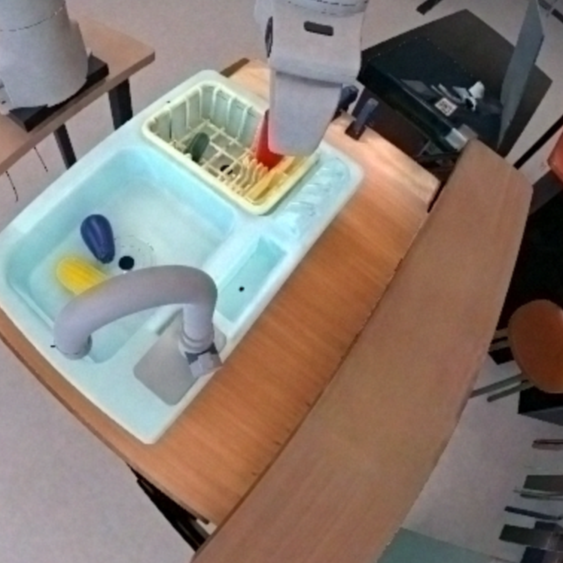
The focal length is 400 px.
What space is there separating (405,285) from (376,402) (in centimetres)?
12.6

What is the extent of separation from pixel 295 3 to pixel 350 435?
0.350m

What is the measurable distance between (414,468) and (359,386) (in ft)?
0.322

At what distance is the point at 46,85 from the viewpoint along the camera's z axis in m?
0.454

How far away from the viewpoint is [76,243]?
40.8 cm

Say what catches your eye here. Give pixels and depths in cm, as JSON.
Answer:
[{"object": "purple eggplant", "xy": [93, 225], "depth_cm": 38.2}, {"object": "black case", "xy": [423, 76], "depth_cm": 80.4}, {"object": "yellow dish rack", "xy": [280, 177], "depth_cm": 43.5}, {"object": "stool", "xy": [554, 365], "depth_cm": 90.3}, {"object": "grey faucet spout", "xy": [169, 282], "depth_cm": 17.3}]

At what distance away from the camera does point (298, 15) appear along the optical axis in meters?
0.238

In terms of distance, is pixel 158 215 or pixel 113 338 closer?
pixel 113 338

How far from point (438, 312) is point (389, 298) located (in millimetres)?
60

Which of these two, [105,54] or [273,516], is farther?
[105,54]

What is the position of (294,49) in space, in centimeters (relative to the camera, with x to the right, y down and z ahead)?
(1.2, -15.4, 23.5)

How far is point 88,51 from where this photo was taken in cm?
52.8

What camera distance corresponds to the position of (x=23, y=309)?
31.4 cm

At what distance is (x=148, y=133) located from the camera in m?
0.406

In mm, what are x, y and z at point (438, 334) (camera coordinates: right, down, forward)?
(163, 54, 389)

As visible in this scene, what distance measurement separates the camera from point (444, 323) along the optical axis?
0.395m

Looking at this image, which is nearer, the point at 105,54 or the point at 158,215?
the point at 158,215

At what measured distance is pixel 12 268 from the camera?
33.9 centimetres
